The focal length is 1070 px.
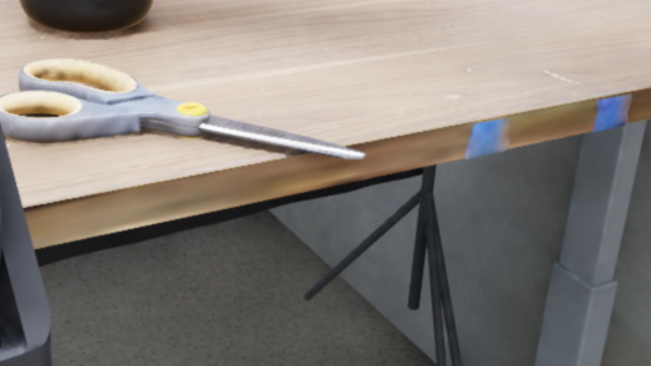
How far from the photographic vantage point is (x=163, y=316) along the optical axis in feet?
6.440

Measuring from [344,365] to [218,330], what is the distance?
243mm

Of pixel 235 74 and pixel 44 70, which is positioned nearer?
pixel 44 70

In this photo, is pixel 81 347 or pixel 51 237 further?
pixel 81 347

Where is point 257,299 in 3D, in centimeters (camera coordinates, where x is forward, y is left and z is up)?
(203.6, 13.1, -22.2)

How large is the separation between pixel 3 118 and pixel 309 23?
0.276 metres

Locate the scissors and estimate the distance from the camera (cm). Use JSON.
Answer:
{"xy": [187, 120], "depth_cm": 56.3}

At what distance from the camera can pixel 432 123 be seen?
60.9 cm

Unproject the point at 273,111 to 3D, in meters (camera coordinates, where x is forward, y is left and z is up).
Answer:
(0.611, 0.030, 0.041)

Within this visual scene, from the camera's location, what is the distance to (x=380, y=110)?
623 millimetres

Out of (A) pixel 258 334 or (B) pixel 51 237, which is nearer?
(B) pixel 51 237

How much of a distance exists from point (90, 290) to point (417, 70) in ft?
4.780

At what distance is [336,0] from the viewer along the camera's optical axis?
2.680ft

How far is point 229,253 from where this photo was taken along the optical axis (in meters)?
2.185

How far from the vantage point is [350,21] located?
771mm

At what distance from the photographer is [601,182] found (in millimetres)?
1354

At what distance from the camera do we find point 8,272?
23.8 centimetres

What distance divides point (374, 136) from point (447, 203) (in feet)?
3.928
